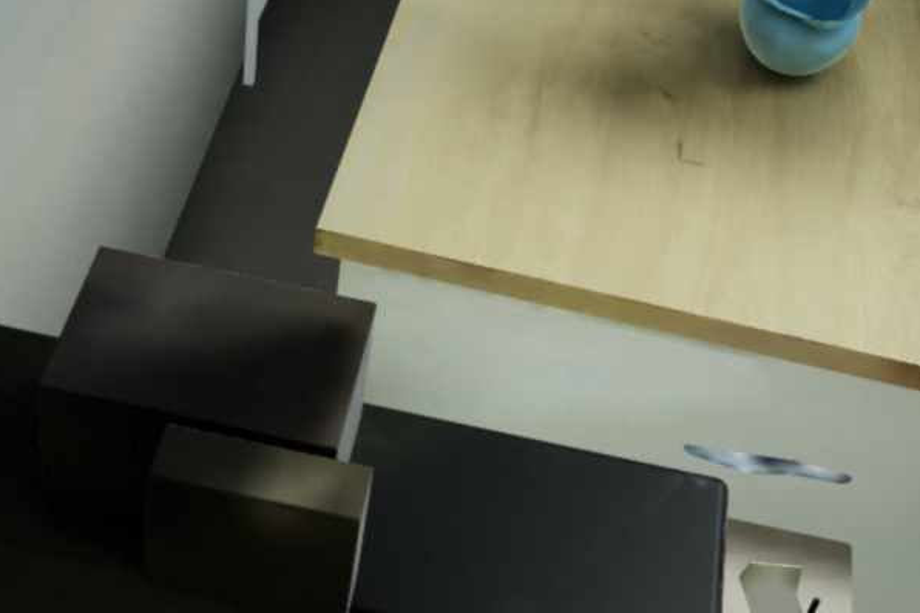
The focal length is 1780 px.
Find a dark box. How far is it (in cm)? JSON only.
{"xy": [223, 528], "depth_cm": 77.0}
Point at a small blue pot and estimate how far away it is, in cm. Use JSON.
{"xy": [783, 25], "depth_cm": 146.8}
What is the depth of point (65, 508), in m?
0.839
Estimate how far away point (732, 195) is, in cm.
139.9
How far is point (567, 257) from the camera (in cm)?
133.2
